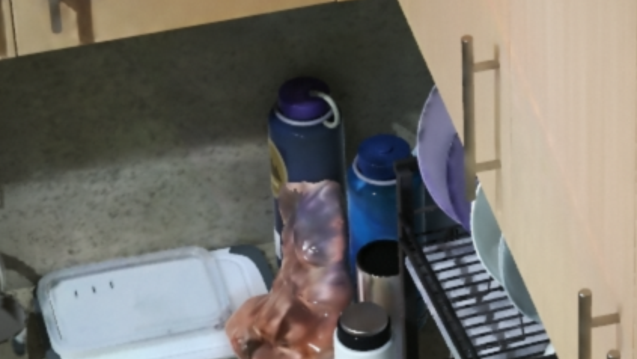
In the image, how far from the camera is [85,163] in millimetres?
4606

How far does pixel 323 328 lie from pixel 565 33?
1.169m

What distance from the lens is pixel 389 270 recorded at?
4.415 meters

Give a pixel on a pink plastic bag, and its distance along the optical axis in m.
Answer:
[312, 231], 4.533 m

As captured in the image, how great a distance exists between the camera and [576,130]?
3417 mm

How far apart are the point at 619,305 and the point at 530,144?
0.974 ft

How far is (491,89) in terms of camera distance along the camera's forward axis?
375.2 centimetres

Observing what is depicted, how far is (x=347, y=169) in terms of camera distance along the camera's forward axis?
4.711m

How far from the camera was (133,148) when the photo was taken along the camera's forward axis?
181.48 inches

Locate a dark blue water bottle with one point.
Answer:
(295, 131)

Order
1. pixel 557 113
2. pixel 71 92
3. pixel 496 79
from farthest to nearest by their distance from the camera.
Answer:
pixel 71 92 → pixel 496 79 → pixel 557 113

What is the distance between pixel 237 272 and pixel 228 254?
0.039m

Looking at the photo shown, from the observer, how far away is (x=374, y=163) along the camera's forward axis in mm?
4438

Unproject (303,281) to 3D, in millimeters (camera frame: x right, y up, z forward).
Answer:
(-19, -125, 4522)

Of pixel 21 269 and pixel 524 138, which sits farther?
pixel 21 269

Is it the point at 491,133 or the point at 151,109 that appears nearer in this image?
the point at 491,133

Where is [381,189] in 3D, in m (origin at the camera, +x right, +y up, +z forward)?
(0.077, -0.012, 4.447)

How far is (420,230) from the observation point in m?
4.509

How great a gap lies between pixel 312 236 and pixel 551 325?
35.30 inches
